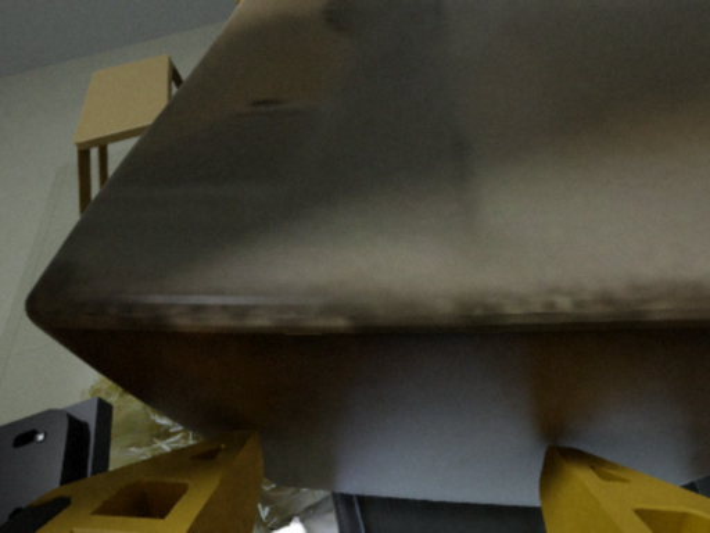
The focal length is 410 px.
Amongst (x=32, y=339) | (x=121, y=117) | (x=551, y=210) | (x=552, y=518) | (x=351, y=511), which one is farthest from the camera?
(x=32, y=339)

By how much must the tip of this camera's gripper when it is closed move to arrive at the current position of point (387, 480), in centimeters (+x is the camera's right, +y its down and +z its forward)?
(0.0, 2.4, 3.5)

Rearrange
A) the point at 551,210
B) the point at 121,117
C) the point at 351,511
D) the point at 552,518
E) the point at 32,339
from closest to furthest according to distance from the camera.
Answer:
1. the point at 551,210
2. the point at 552,518
3. the point at 351,511
4. the point at 121,117
5. the point at 32,339

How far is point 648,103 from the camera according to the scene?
0.073 metres

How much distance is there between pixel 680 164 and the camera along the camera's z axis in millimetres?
62

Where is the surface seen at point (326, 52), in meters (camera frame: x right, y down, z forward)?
(-0.007, -0.053, 0.103)

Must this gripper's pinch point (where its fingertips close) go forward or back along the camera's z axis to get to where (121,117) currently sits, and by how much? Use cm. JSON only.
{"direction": "forward", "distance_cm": 89.9}

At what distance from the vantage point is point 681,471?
9.6 cm

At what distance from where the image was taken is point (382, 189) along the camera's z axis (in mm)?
66

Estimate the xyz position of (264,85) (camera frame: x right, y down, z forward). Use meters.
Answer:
(-0.021, -0.041, 0.094)

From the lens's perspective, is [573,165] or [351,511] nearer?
[573,165]

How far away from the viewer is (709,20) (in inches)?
3.43

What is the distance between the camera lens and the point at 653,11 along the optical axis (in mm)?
93

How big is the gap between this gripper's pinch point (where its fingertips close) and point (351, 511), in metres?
0.080

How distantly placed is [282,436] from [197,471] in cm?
2.5

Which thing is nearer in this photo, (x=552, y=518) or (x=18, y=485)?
(x=552, y=518)

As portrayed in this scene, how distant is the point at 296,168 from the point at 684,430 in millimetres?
84

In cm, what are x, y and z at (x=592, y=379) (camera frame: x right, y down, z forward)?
(3.5, 1.6, 6.0)

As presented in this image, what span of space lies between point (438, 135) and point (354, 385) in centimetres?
4.5

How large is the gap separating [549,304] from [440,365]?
1.7 cm

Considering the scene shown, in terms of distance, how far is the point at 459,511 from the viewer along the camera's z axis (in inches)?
5.76

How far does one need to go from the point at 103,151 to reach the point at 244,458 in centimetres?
156.7

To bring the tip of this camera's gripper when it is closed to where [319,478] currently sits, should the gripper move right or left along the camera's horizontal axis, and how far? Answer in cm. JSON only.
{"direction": "left", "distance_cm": 2.1}

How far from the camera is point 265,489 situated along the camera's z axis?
66.6 centimetres

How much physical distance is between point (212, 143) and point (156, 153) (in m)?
0.011

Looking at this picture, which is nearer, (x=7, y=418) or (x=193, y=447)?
(x=193, y=447)

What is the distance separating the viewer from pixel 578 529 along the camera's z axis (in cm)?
7.0
